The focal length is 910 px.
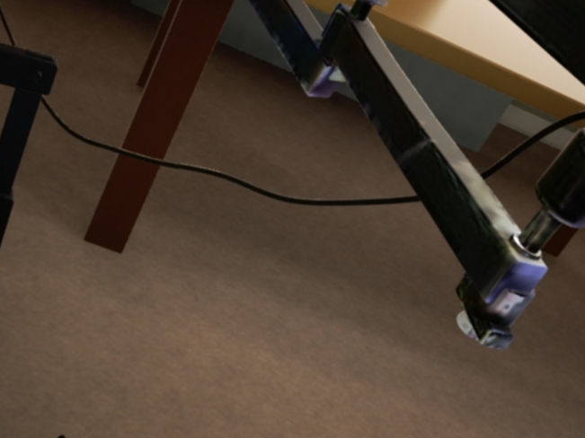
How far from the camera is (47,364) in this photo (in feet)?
5.513

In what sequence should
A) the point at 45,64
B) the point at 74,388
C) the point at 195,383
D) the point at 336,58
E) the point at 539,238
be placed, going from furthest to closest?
the point at 195,383 → the point at 74,388 → the point at 45,64 → the point at 336,58 → the point at 539,238

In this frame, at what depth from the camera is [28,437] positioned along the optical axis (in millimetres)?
1535

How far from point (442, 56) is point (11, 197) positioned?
46.68 inches

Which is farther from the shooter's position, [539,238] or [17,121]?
[17,121]

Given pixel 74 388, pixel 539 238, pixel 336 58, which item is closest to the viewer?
pixel 539 238

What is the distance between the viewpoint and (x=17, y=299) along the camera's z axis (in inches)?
70.10

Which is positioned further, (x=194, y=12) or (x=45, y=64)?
(x=194, y=12)

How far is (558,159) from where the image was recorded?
372 mm

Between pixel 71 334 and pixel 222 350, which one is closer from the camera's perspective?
pixel 71 334

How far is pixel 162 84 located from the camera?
1804mm

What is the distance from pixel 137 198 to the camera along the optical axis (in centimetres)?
194.9

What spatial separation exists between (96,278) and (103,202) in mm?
163

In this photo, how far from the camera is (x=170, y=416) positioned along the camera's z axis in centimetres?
171.0

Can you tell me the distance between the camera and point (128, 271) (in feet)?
6.548

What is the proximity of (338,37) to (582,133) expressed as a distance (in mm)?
225

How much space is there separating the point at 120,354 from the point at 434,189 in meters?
1.427

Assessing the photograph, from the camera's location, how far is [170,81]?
5.904 feet

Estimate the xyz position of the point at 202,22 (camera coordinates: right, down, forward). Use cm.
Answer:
(-17.0, -37.1, 173.3)

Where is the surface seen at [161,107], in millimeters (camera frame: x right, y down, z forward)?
(-262, -223, 1831)

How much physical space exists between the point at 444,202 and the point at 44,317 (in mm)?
1462

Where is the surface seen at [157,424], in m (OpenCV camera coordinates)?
(-0.247, 0.376, 1.683)

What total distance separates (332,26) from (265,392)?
4.602ft
